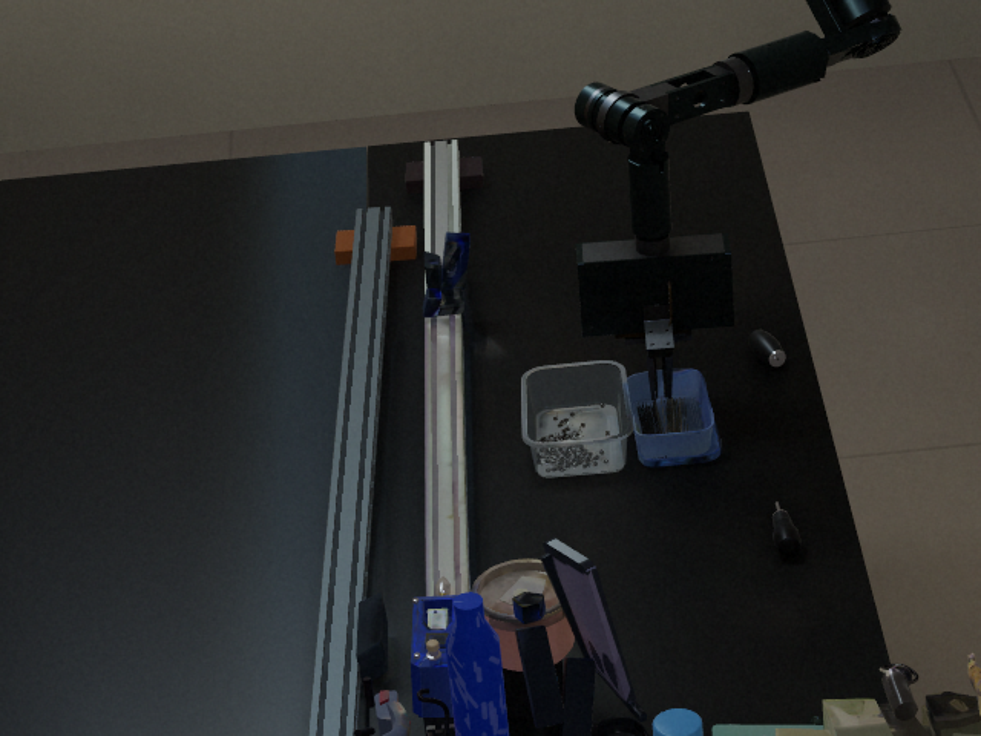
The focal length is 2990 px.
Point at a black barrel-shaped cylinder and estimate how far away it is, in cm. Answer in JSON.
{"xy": [761, 347], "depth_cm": 308.3}
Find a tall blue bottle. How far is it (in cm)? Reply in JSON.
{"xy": [480, 649], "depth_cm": 239.7}
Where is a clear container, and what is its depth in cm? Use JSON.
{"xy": [587, 384], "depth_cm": 304.0}
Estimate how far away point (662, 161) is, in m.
2.877
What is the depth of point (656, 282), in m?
2.932
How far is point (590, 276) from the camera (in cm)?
292.8
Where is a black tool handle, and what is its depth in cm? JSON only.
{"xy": [784, 526], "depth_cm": 279.0}
